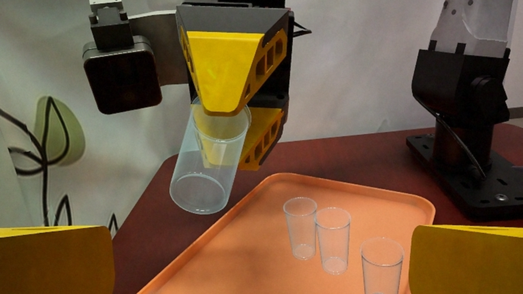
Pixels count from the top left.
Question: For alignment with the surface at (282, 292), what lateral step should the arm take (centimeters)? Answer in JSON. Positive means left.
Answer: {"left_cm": -1.9}

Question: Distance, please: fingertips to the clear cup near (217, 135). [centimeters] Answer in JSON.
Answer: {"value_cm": 8.3}

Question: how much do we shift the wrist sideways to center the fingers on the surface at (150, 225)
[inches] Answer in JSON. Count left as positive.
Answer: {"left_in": 5.4}

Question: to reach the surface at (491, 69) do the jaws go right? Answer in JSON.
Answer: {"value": true}

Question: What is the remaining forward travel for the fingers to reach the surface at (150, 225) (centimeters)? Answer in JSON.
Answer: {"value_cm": 33.6}

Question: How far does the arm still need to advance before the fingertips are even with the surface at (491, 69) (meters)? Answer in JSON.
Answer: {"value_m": 0.309}

